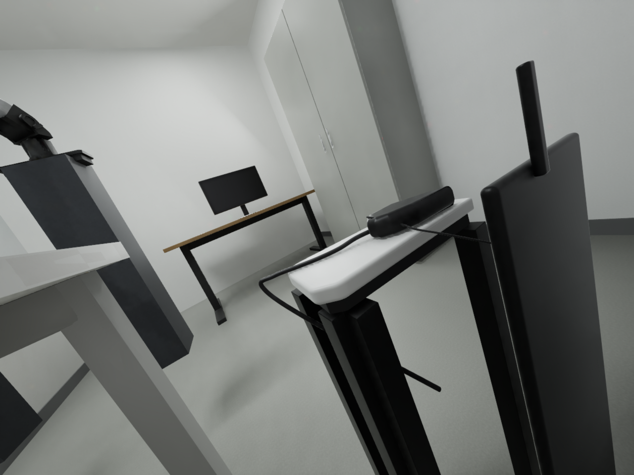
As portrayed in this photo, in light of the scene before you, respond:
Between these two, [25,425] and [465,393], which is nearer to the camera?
[465,393]

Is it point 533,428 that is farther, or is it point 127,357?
point 127,357

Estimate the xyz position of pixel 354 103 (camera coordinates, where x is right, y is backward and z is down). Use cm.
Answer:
(22.5, -125.9, -80.8)

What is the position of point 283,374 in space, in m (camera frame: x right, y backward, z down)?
(-0.155, -0.960, 0.630)

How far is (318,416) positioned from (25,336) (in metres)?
0.782

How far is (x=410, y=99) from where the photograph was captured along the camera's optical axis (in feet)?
4.443

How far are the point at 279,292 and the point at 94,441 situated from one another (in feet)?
4.067

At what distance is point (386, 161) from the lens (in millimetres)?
1254

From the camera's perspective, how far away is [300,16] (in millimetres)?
1303

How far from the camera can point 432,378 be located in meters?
0.700

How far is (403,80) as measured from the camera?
4.328ft

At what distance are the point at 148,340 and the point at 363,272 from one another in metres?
0.863

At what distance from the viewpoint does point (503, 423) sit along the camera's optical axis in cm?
40.3

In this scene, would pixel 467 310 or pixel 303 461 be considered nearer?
pixel 303 461

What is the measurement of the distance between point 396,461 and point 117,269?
2.868 feet

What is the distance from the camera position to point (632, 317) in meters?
0.643

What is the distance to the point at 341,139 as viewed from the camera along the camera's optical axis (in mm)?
1471
